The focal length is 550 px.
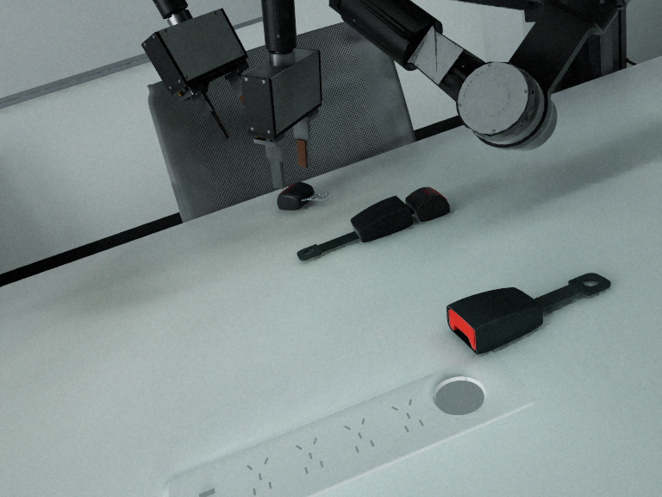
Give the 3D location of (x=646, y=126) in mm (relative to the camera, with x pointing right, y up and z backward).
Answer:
(463, 179, -810)

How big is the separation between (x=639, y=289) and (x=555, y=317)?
0.082 metres

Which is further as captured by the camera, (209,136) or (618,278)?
(209,136)

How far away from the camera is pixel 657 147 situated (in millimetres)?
742

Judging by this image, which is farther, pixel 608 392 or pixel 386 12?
pixel 386 12

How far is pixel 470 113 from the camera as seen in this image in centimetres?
58.8

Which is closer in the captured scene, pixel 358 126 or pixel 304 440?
pixel 304 440

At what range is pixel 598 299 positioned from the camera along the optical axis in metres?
0.510

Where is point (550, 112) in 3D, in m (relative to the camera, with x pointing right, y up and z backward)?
(0.243, 0.150, -0.612)

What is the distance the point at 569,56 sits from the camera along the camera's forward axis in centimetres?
58.5

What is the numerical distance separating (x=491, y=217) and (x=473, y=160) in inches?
8.00

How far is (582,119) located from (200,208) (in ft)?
2.166

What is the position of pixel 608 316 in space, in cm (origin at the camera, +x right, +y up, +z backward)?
(24.6, -6.0, -48.8)

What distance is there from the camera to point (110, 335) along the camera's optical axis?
2.266 feet

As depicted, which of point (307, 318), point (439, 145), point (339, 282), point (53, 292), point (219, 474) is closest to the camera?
point (219, 474)

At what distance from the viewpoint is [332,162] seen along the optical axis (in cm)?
102.7

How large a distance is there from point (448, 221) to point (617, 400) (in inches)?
13.67

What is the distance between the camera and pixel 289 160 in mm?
1019

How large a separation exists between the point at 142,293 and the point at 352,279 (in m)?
0.309

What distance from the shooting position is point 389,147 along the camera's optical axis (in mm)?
1027

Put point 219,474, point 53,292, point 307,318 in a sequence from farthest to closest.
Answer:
point 53,292 > point 307,318 > point 219,474

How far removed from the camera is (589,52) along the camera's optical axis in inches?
41.43

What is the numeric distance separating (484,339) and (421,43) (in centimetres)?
33.6
